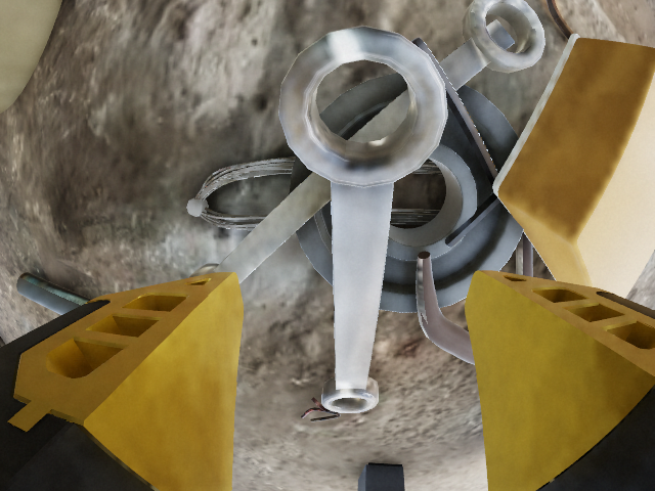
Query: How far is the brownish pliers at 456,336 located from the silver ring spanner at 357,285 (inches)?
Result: 2.9
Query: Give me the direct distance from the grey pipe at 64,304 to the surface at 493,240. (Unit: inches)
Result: 13.4
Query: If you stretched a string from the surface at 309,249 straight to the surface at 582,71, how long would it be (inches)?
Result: 6.4
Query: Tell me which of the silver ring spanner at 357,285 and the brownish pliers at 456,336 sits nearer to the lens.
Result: silver ring spanner
